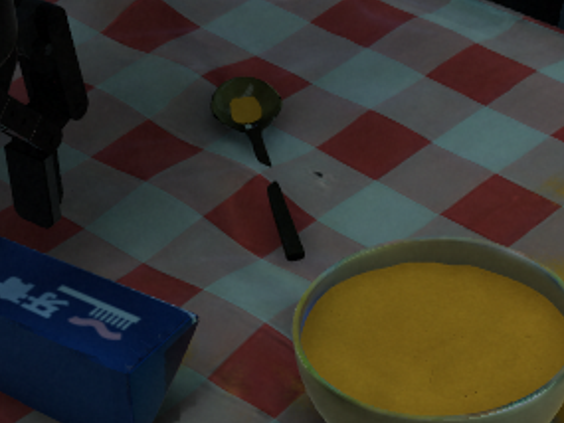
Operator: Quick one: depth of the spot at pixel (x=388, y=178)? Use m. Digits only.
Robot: 1.054
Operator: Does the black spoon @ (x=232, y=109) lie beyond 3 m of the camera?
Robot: no
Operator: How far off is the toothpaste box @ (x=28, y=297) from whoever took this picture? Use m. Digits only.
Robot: 0.920
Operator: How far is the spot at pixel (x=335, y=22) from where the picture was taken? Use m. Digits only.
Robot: 1.164
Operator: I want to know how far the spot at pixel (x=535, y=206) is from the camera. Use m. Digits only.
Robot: 1.030
